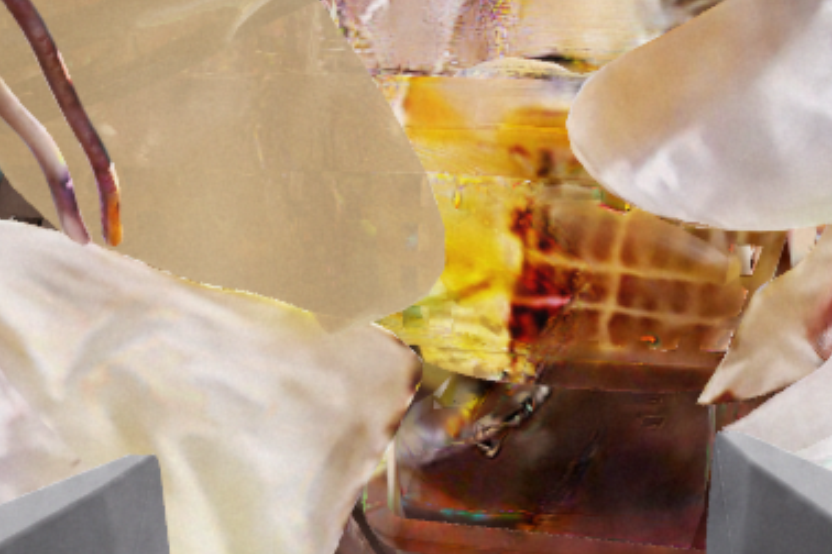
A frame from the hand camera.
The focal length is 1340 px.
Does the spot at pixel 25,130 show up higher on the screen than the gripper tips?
yes
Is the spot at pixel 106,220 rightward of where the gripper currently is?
no
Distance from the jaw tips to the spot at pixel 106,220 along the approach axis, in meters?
0.22 meters
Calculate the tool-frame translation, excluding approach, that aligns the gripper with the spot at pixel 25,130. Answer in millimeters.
left by 108 millimeters / down by 25 millimeters
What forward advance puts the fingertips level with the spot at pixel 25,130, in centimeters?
20 centimeters
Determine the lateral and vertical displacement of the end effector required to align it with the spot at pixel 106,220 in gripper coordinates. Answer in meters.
left by 0.10 meters / down by 0.06 meters
